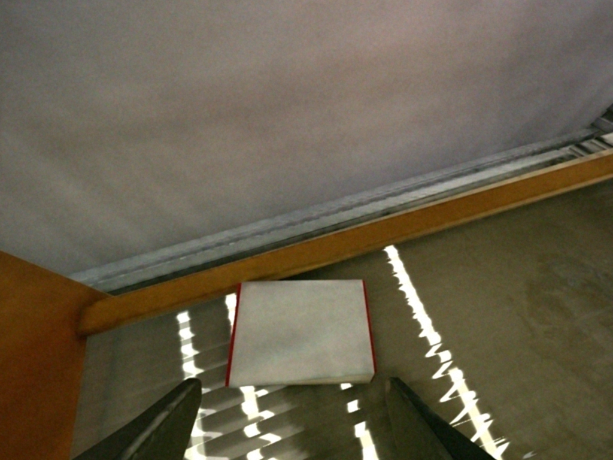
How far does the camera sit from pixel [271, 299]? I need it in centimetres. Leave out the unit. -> 11.4
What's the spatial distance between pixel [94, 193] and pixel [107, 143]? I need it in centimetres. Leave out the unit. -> 4.3
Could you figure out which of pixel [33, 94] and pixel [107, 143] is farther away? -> pixel [107, 143]
